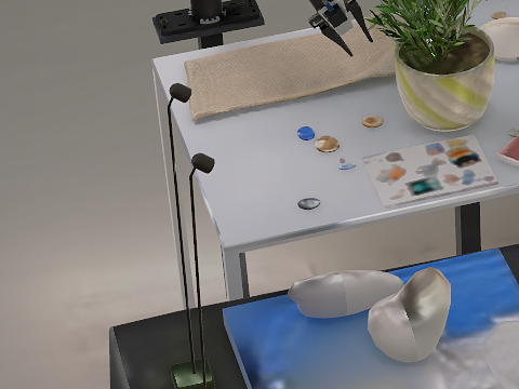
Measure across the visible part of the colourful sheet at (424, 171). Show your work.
True size ≈ 21.2 cm
Edge pixels: (373, 183), (486, 158)
Size in pixels = √((486 - 373)² + (183 - 158)²) = 116 px
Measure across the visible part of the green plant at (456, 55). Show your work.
True size ≈ 18.6 cm
Edge pixels: (394, 72), (494, 45)
Size in pixels = √((494 - 394)² + (72 - 45)²) = 104 px
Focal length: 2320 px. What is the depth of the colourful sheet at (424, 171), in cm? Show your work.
Depth = focal length · true size / size in pixels = 2320 · 21.2 / 116 = 424.0 cm
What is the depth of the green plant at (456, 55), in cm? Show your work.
Depth = focal length · true size / size in pixels = 2320 · 18.6 / 104 = 414.9 cm
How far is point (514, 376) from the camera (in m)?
3.699
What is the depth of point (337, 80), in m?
4.387
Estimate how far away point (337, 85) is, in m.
4.366
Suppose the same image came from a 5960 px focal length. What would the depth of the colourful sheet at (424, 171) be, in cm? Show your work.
Depth = focal length · true size / size in pixels = 5960 · 21.2 / 116 = 1089.2 cm
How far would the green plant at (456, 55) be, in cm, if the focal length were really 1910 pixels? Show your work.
Depth = focal length · true size / size in pixels = 1910 · 18.6 / 104 = 341.6 cm
